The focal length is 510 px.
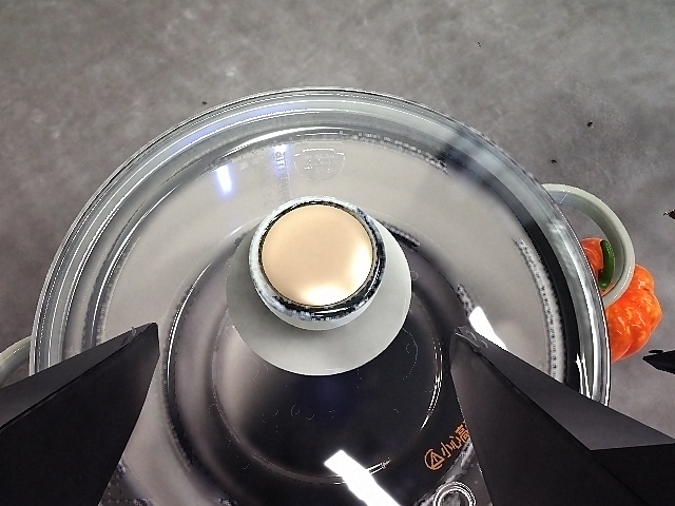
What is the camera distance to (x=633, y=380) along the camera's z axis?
342 millimetres

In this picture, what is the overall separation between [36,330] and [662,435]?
21.4 cm

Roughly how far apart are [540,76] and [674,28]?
146mm

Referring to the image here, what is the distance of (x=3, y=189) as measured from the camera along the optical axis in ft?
1.309

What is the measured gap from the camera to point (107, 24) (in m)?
0.473

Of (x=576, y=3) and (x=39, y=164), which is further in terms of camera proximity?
(x=576, y=3)

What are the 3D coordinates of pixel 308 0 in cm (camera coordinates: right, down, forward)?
(-2.8, -24.0, 48.8)

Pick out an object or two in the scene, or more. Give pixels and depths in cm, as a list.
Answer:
- green pot [625, 274]: 24.2 cm

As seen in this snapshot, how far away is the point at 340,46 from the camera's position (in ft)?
1.523

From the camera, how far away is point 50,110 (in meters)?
0.431

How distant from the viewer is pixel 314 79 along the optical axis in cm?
44.8

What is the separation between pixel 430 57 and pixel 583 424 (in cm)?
43.3

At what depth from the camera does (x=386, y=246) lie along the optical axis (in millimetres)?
199

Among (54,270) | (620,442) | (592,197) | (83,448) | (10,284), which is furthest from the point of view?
(10,284)

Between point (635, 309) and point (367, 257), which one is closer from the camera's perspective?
point (367, 257)

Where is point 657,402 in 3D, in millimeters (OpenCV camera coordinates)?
(209, 97, 336)

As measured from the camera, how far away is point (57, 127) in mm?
424

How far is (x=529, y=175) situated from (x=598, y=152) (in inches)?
8.63
